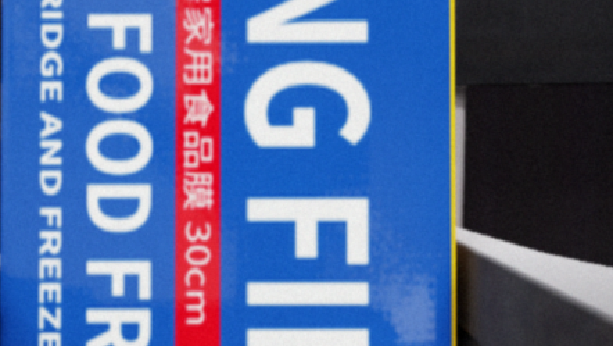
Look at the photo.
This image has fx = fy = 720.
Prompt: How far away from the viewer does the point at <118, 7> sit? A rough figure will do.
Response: 3 inches

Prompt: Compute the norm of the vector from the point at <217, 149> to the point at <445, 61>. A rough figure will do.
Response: 1 inch

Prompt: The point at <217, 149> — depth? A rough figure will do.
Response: 3 inches

